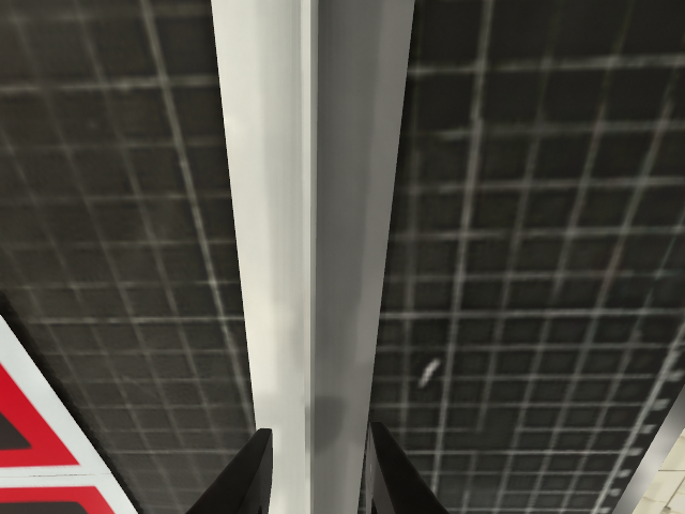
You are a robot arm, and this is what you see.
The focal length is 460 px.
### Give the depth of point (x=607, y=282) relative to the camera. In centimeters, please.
9.3 centimetres

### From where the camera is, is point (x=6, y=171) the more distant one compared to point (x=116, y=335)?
no

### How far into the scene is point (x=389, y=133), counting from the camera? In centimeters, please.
7.5 centimetres

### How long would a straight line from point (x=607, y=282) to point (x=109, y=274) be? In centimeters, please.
10.2 centimetres

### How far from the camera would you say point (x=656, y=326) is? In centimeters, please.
9.9 centimetres

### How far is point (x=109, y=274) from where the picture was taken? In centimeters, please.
9.6 centimetres

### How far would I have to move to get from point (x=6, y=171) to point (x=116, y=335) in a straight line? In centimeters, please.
4.1 centimetres

